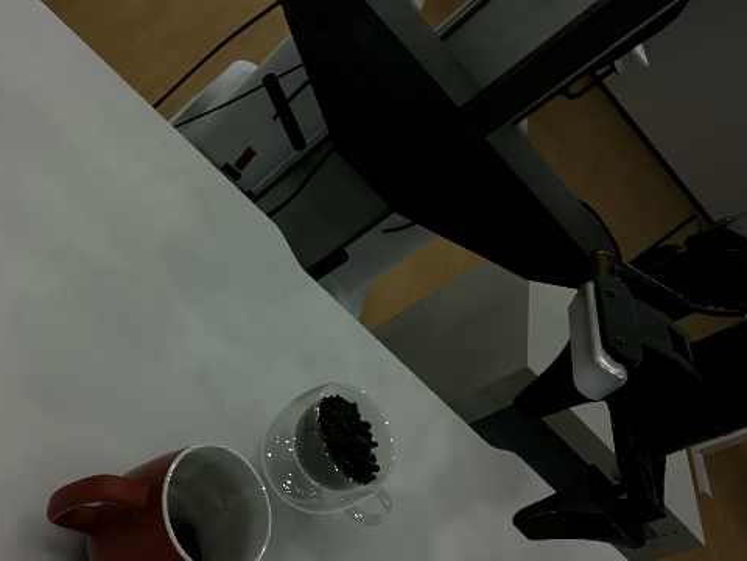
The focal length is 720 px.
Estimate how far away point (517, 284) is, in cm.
153.7
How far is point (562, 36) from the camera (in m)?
0.764
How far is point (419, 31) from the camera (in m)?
0.913
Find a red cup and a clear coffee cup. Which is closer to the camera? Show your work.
Red cup: at (145, 504), depth ≈ 40.9 cm
Clear coffee cup: at (307, 479), depth ≈ 53.7 cm
Compare the depths: 40.9 < 53.7
Closer: red cup
